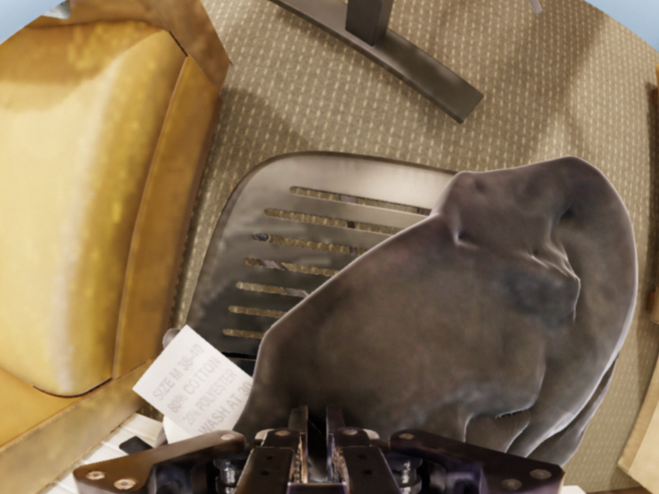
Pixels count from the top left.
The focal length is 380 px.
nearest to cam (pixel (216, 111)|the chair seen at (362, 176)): chair seen at (362, 176)
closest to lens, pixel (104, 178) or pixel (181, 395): pixel (181, 395)
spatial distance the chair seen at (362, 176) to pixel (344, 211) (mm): 41
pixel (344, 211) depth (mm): 377
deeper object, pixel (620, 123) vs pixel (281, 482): pixel (620, 123)
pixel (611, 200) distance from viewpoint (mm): 220
